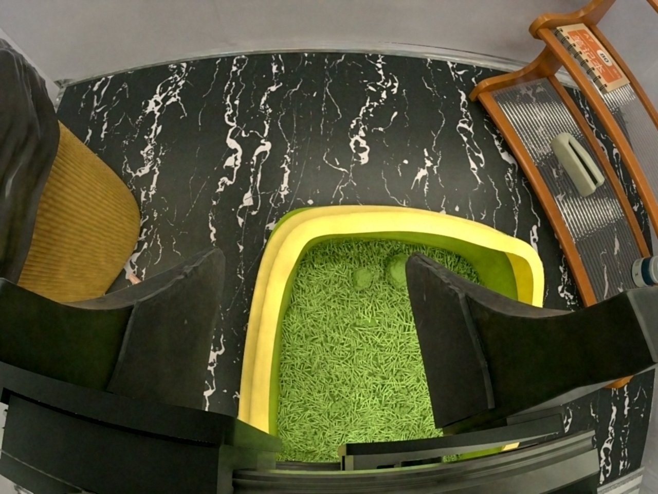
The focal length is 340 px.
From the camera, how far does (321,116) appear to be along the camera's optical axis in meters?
0.441

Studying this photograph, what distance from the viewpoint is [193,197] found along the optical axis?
41.9 centimetres

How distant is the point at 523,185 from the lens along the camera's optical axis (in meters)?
0.425

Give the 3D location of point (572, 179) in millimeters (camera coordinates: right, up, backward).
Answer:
(359, 100, -402)

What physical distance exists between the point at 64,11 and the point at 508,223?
0.738m

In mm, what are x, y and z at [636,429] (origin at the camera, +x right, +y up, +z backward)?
(527, -313, -348)

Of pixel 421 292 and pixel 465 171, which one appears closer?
pixel 421 292

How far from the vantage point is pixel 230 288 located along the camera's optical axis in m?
0.396

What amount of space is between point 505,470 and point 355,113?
1.520ft

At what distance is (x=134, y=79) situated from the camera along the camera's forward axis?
46.1cm

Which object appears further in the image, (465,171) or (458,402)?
(465,171)

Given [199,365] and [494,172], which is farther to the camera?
[494,172]

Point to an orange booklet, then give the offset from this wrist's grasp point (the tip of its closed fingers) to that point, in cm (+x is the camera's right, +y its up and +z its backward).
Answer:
(593, 58), offset (33.7, 23.7, -14.4)

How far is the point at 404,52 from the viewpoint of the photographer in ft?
1.557

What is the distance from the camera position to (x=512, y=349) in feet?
0.228

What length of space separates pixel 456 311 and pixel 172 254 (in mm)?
389

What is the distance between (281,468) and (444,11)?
21.66 inches

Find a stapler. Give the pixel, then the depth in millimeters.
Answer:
[574,155], 383 millimeters

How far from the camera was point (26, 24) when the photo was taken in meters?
0.311
